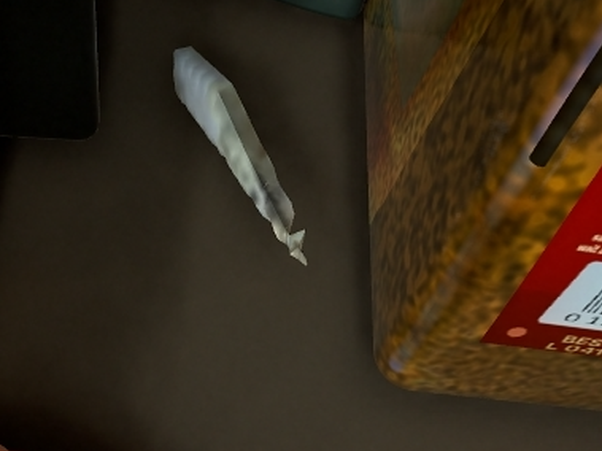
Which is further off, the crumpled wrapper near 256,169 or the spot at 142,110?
the spot at 142,110
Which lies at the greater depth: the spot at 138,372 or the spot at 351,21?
the spot at 351,21
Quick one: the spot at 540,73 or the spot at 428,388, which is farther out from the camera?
the spot at 428,388
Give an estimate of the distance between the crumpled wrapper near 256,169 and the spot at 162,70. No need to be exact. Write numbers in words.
five centimetres
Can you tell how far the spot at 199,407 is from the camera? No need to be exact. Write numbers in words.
thirteen centimetres
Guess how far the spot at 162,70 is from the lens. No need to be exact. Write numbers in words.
eighteen centimetres
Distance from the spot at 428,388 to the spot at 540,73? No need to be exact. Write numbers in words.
seven centimetres
